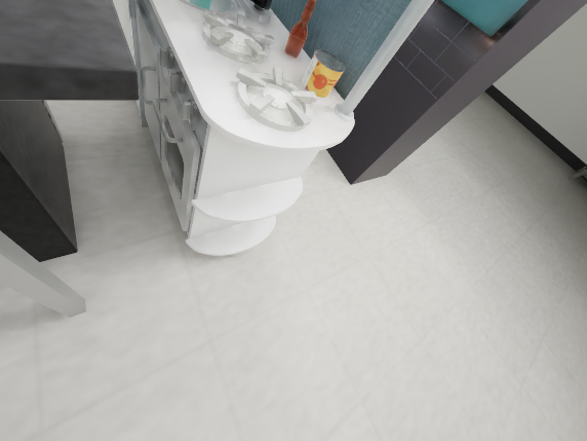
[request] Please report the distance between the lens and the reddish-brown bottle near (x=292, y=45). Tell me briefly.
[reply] The depth of the reddish-brown bottle near (x=292, y=45) is 17.5 inches.
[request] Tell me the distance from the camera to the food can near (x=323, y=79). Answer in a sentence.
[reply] The food can near (x=323, y=79) lies at roughly 15.8 inches from the camera.
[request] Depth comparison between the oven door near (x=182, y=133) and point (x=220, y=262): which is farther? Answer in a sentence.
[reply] Of the oven door near (x=182, y=133) and point (x=220, y=262), the one with the larger depth is point (x=220, y=262).
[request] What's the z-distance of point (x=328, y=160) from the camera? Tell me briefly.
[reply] The picture puts point (x=328, y=160) at a depth of 44.8 inches.
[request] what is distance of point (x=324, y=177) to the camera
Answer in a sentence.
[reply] In this image, the depth of point (x=324, y=177) is roughly 42.3 inches.
